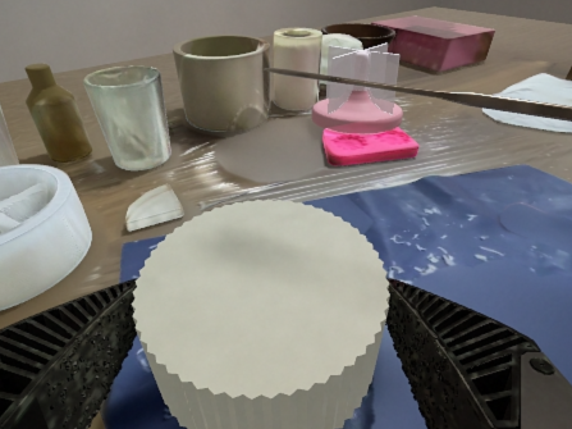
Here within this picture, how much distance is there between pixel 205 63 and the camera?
31.9cm

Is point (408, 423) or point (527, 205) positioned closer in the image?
point (408, 423)

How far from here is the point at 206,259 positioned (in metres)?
0.127

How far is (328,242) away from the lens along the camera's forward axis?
0.134 meters

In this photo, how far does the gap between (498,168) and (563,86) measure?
28.0cm

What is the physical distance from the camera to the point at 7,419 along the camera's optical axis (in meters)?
0.073

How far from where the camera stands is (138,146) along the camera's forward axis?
28.4 cm

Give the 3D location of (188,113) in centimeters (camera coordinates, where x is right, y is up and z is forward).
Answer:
(-10.0, 10.4, 36.3)

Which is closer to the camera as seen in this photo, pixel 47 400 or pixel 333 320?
pixel 47 400

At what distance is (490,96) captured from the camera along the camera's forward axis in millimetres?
102

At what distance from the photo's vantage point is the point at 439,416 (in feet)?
0.310

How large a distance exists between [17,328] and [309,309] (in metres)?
0.085

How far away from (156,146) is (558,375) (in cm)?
28.8

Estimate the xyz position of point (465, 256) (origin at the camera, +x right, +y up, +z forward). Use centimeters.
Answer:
(11.0, -2.6, 21.6)

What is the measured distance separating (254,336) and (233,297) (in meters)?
0.016

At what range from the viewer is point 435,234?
0.232 meters
